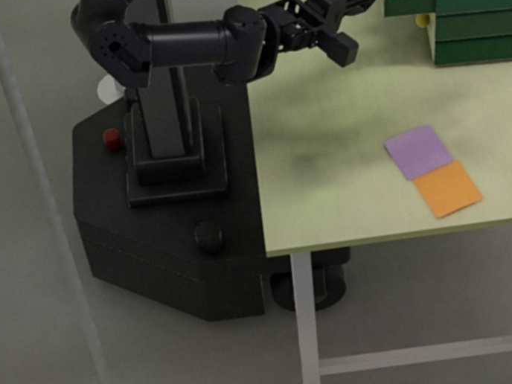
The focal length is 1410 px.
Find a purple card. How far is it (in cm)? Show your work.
Location: (414, 149)
Opposite edges: (395, 161), (441, 141)
Apparent size = sqrt((441 - 395)^2 + (161 - 141)^2) = 50 px
True size: about 9.9 cm
Depth = focal length * true size / apparent size = 1410 * 9.9 / 50 = 279.2 cm
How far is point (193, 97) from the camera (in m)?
3.179
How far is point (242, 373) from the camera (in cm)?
319.8
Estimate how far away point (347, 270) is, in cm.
336.0
